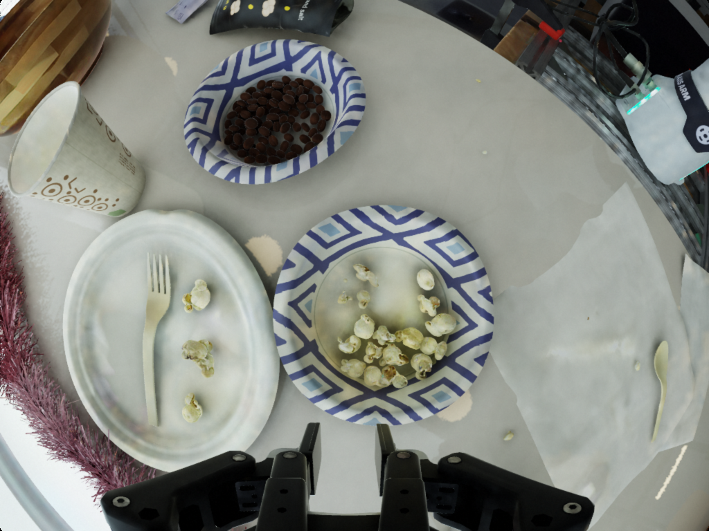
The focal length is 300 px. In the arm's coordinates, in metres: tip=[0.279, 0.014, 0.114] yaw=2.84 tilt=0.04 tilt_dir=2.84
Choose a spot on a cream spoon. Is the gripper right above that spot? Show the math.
Cream spoon: pixel (660, 350)
Spot straight below the gripper: (347, 413)
Gap right in the picture ≈ 0.374 m
Gap up in the picture ≈ -0.003 m
Picture right, in the arm's axes = (cos(yaw), sin(yaw)) = (cos(2.84), sin(2.84)) = (-0.955, 0.297)
Picture up, in the arm's axes = (-sin(yaw), cos(yaw)) = (-0.297, -0.955)
Move = gap right × picture right + gap up × picture up = 0.374 × (-0.955, 0.297) + (-0.003) × (-0.297, -0.955) = (-0.356, 0.114) m
Goal = tip + move = (0.279, 0.014) + (-0.356, 0.114) = (-0.077, 0.128) m
Length of the move = √((-0.356)² + 0.114²) = 0.374 m
Lined up (within 0.02 m)? 0.374 ≥ 0.02, so no
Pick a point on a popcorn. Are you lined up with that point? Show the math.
Popcorn: pixel (201, 296)
Spot straight below the gripper: (347, 413)
Gap right in the picture ≈ -0.109 m
Gap up in the picture ≈ 0.074 m
Picture right, in the arm's axes = (cos(yaw), sin(yaw)) = (cos(2.84), sin(2.84)) = (-0.955, 0.297)
Picture up, in the arm's axes = (-sin(yaw), cos(yaw)) = (-0.297, -0.955)
Move = gap right × picture right + gap up × picture up = -0.109 × (-0.955, 0.297) + 0.074 × (-0.297, -0.955) = (0.082, -0.103) m
Goal = tip + move = (0.279, 0.014) + (0.082, -0.103) = (0.361, -0.089) m
Length of the move = √(0.082² + (-0.103)²) = 0.132 m
Lined up (within 0.02 m)? 0.132 ≥ 0.02, so no
